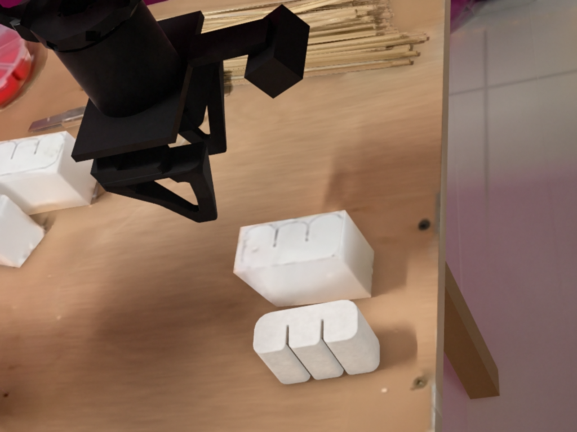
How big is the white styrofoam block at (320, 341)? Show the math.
Physical size ≈ 7.6 cm
Edge pixels: (255, 351), (374, 333)
Size in the image = sqrt((374 - 255)^2 + (351 - 333)^2) = 120 px
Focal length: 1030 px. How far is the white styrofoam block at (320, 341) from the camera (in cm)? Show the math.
Depth = focal length * physical size / size in the image = 1030 * 7.6 / 120 = 65.2 cm
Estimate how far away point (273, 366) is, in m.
0.656
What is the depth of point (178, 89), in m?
0.583
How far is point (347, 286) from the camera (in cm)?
68.0
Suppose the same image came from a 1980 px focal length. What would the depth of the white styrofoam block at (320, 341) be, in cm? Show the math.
Depth = focal length * physical size / size in the image = 1980 * 7.6 / 120 = 125.4 cm
